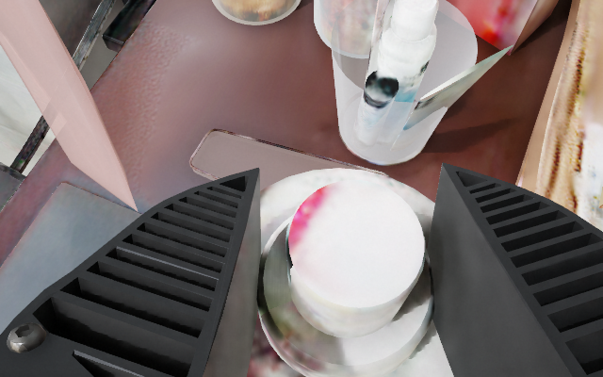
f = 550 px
Give me the difference in range between the point at <591, 125> and the translucent pink sheet at <45, 58>, the first being farther. In m, please. A rough figure will do. Leave out the unit. -> 0.11
Distance of the point at <157, 86> from the lens? In m, please. A rough figure will do. Leave out the unit. -> 0.38
Check if the point at <240, 329> is closer to camera than the point at <586, 69>. True or false? -> True
In terms of distance to the camera, which is greater: the point at <96, 229> or the point at <543, 258>? -> point at <96, 229>
